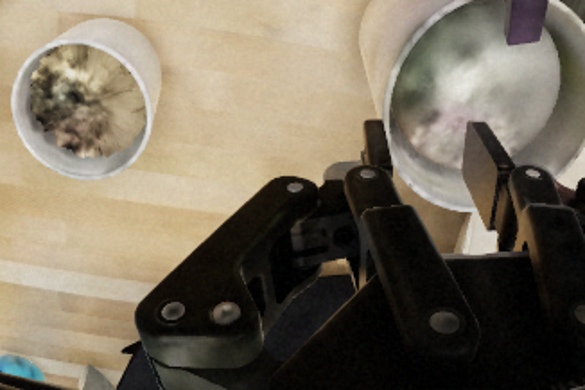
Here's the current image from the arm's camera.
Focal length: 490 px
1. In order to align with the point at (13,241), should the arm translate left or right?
left
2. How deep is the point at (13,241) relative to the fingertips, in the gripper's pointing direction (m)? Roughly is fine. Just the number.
0.12
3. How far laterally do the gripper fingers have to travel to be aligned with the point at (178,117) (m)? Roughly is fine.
left by 0.13
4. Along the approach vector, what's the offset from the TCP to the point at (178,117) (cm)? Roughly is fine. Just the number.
13
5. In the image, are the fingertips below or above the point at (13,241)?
above
